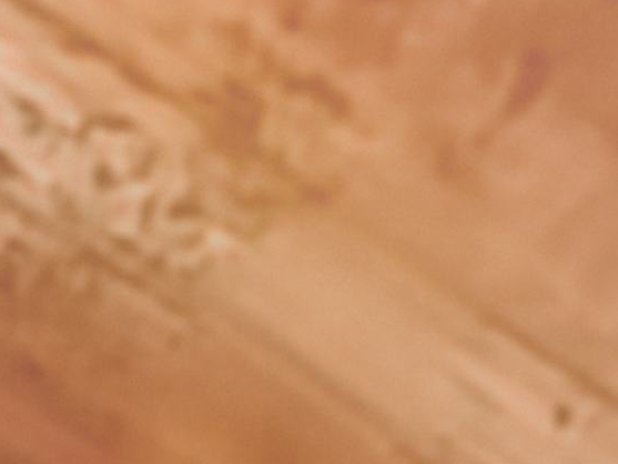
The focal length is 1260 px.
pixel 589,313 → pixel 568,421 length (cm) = 1.1
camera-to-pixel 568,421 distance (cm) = 12.9
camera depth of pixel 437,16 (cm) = 11.9
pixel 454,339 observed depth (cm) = 12.6
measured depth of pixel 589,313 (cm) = 12.6
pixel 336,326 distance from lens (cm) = 12.6
